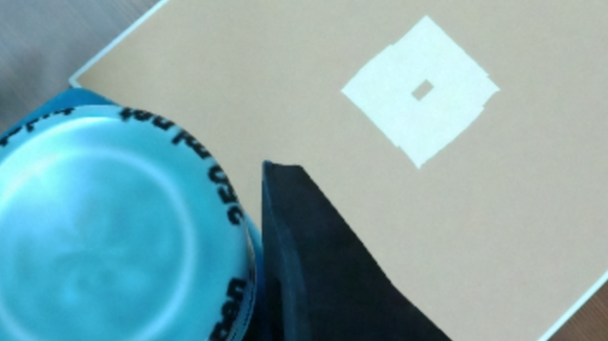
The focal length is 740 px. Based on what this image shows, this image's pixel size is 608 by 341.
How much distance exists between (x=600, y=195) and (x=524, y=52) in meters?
0.06

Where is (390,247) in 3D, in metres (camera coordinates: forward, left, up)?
(0.261, -0.029, -0.026)

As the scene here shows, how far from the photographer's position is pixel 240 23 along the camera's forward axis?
269 mm

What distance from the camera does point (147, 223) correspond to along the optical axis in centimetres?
7.1

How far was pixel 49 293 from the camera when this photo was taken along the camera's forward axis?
6.9cm

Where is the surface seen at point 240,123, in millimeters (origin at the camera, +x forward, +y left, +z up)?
(264, 23, 17)

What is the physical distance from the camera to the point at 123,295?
7.0 cm

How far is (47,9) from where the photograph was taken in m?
0.37

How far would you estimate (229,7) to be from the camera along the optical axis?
10.62 inches

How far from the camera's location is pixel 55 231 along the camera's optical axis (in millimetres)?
70

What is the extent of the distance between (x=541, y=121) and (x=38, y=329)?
232 mm

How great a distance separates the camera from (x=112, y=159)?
7.3 centimetres

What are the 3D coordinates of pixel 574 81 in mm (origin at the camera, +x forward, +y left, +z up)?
(274, -97, 32)

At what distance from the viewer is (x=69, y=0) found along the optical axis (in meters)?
0.37
